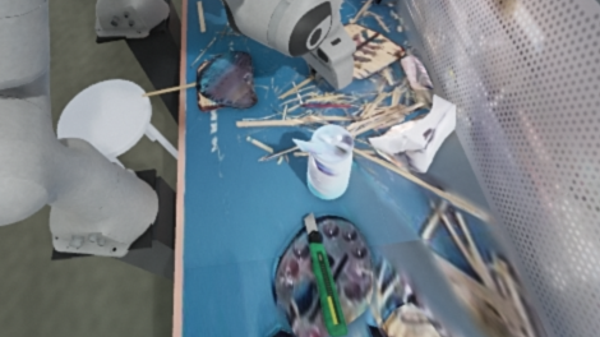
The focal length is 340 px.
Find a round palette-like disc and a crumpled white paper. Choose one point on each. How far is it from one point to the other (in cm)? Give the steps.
Round palette-like disc: pixel (355, 275), depth ≈ 58.6 cm
Crumpled white paper: pixel (405, 143), depth ≈ 66.7 cm
Offset in the image plane ≈ 25.9 cm
Depth offset = 66.7 - 58.6 = 8.1 cm
Straight-line distance = √(offset in the image plane² + depth offset²) = √(25.9² + 8.1²) = 27.1 cm
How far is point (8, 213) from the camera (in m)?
0.357
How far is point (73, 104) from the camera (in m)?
1.280
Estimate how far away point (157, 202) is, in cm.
70.5
